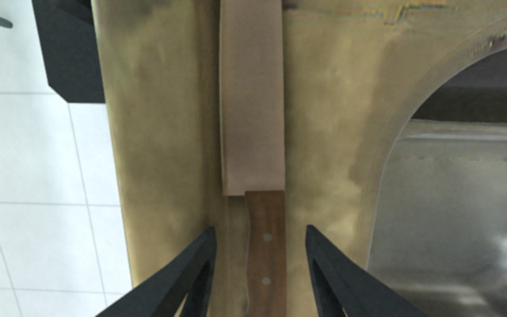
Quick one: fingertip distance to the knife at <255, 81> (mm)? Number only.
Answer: 76
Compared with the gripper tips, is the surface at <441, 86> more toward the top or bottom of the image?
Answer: top
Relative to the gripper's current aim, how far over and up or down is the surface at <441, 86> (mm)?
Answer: right: 207 and up: 57
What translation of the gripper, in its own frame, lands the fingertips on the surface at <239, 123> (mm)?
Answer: left: 11, up: 54 and forward: 19
